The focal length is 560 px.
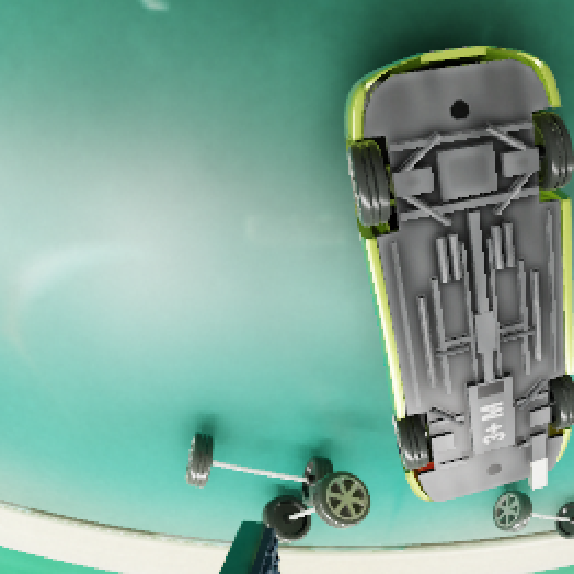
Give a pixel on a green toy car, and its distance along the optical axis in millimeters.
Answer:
(452, 336), 144 millimeters

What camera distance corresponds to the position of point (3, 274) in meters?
0.18

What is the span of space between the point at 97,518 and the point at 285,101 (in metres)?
0.21

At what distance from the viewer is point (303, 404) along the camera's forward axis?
0.671 ft

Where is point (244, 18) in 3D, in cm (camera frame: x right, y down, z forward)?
(-1.3, -6.9, 13.4)

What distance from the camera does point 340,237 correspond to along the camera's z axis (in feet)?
0.55

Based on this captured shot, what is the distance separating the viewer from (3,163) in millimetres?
155

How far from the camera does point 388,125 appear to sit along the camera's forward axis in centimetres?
12.3

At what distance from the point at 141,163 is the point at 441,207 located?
85mm

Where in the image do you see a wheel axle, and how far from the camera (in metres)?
[570,526], 0.245 metres

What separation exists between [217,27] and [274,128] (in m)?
0.03

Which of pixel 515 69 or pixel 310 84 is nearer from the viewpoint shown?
pixel 515 69

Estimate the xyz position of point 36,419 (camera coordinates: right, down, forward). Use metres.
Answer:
(-0.102, 0.057, 0.211)

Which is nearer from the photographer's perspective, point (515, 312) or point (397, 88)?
point (397, 88)

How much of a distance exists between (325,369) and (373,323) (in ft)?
0.08

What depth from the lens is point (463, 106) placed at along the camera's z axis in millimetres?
121

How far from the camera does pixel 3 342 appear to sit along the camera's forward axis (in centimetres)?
19.1

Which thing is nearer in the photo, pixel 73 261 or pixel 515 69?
pixel 515 69

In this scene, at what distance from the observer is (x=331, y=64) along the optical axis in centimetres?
14.1
